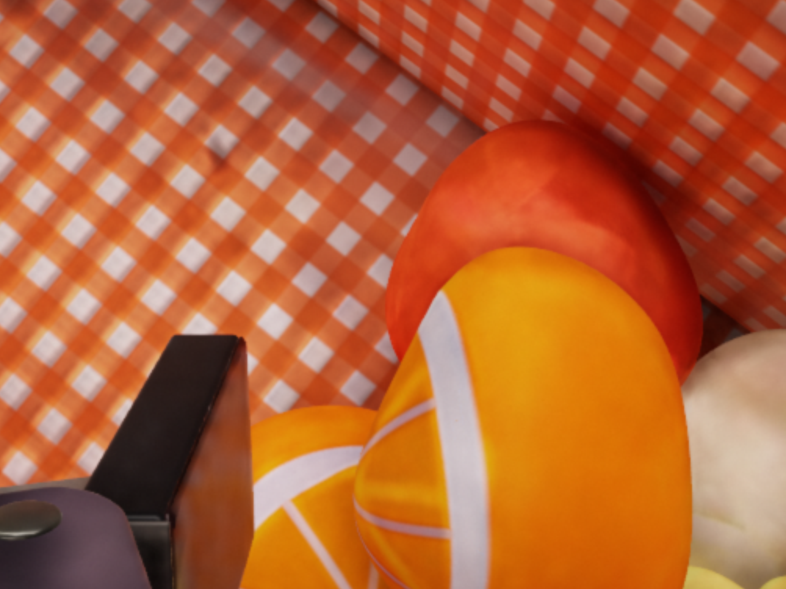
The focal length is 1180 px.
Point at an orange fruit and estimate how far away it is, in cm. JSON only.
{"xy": [530, 433], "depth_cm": 14.1}
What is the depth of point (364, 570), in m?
0.184
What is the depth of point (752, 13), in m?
0.155
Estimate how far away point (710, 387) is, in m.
0.195
